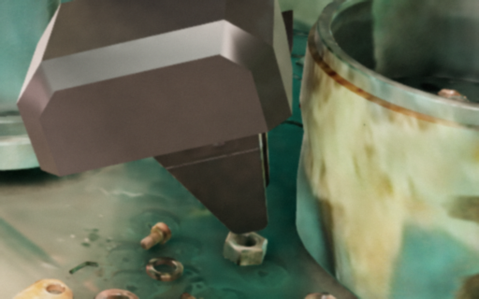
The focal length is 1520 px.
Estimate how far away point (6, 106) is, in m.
0.503
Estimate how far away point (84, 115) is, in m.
0.349
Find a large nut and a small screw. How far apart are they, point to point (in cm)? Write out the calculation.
Large nut: at (251, 248), depth ~ 46.9 cm
Small screw: at (151, 240), depth ~ 47.1 cm
Offset in the image plane ~ 3.1 cm
Depth offset = 47.1 - 46.9 = 0.2 cm
Distance = sqrt(offset in the image plane**2 + depth offset**2) = sqrt(3.1**2 + 0.2**2) = 3.1 cm
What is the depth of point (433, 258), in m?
0.439
